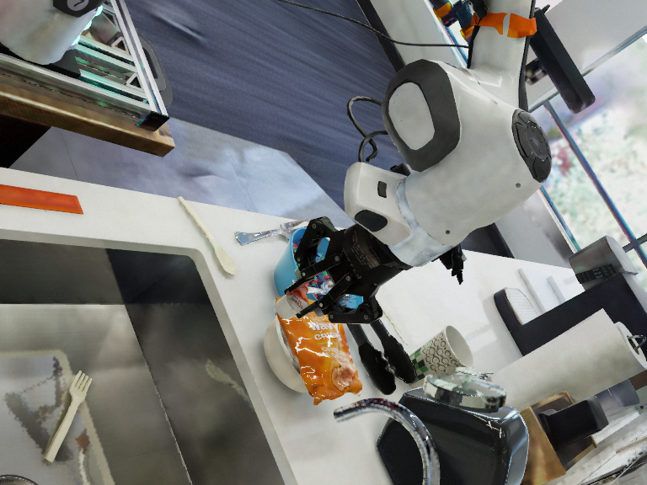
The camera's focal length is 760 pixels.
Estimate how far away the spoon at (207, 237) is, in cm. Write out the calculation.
Real size ≈ 14.0 cm
Endpoints: (177, 197), (235, 273)
Size in the image = √((235 − 177)² + (273 − 197)²) = 96 px
Depth = focal length × real size ÷ size in the image = 760 × 14.0 ÷ 96 = 110.8 cm
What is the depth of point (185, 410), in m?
1.100
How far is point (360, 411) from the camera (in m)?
0.860
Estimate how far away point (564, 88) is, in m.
1.175
